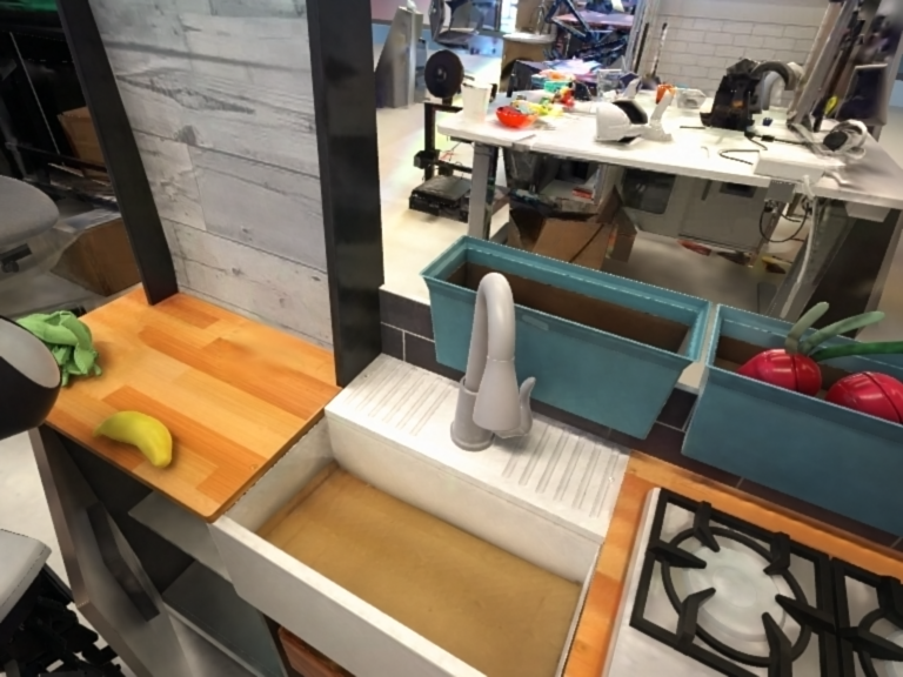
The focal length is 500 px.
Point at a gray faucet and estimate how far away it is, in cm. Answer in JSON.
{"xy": [495, 381], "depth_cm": 36.9}
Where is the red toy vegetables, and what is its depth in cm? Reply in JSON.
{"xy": [782, 369], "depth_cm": 40.0}
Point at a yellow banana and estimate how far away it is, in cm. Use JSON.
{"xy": [160, 446], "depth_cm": 48.8}
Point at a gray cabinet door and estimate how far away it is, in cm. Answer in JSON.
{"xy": [145, 618], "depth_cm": 61.7}
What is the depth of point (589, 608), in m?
0.403
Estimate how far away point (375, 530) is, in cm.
55.4
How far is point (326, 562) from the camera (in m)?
0.512
